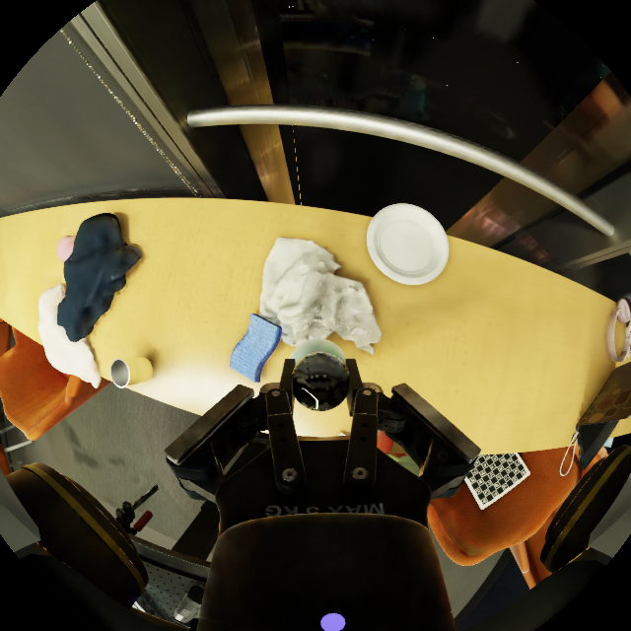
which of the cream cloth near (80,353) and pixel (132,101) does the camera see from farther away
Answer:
The farther one is the cream cloth near (80,353).
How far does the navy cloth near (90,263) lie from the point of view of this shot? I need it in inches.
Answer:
It's about 17.2 in away.
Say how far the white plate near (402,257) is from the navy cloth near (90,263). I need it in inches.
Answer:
Best guess: 26.7 in.
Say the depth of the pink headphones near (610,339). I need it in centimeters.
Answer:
Its depth is about 43.0 cm.
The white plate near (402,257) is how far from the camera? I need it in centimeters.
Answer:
Looks like 48.8 cm.
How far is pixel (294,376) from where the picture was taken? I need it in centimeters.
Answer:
Its depth is about 15.9 cm.
